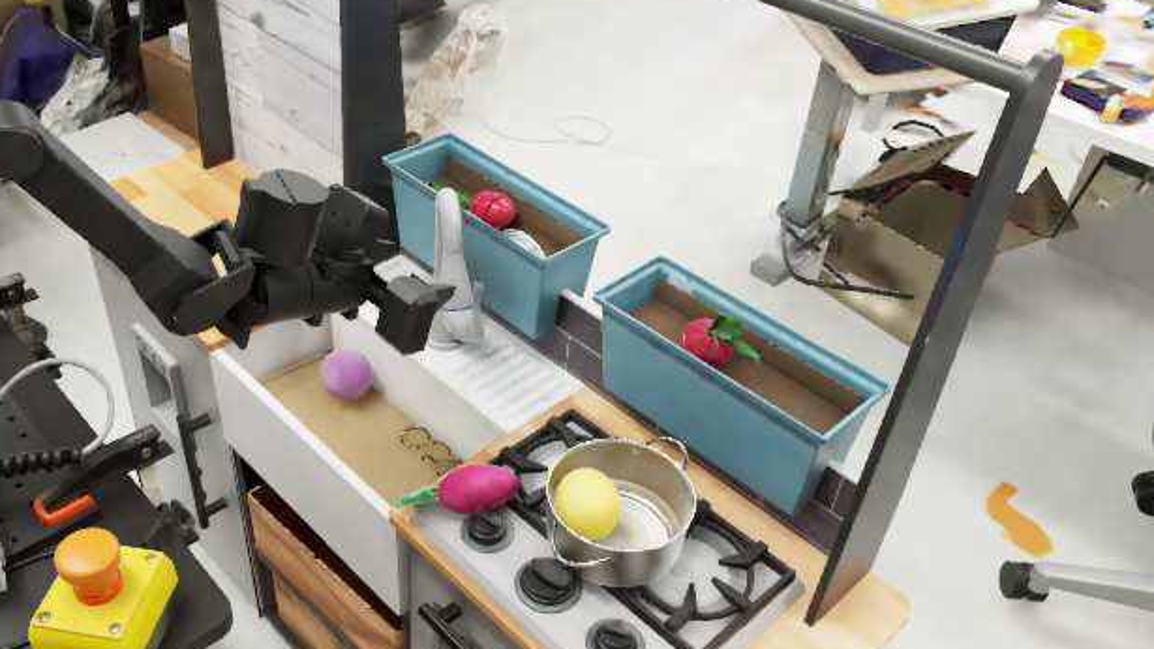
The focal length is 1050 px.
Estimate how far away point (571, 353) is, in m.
1.153
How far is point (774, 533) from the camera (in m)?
1.001
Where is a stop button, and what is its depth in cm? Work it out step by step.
Position in the image: (115, 621)
Endpoints: (48, 592), (164, 632)
Apparent span = sqrt((164 - 48)^2 + (632 - 592)^2) = 123 px
True span ≈ 8.3 cm
Distance = focal length * true span / apparent span = 1050 * 8.3 / 123 = 70.9 cm
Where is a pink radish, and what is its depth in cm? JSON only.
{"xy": [479, 477], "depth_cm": 95.9}
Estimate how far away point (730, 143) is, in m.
2.770
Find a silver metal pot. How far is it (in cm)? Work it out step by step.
Position in the image: (644, 552)
Endpoints: (546, 512), (694, 512)
Apparent span = 694 - 546 = 148 px
True span ≈ 12.9 cm
Distance = focal length * true span / apparent span = 1050 * 12.9 / 148 = 91.5 cm
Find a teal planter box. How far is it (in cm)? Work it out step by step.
Position in the image: (715, 402)
Endpoints: (595, 290), (848, 454)
Apparent span = sqrt((848 - 595)^2 + (454 - 290)^2) = 302 px
True span ≈ 27.4 cm
Distance = focal length * true span / apparent span = 1050 * 27.4 / 302 = 95.3 cm
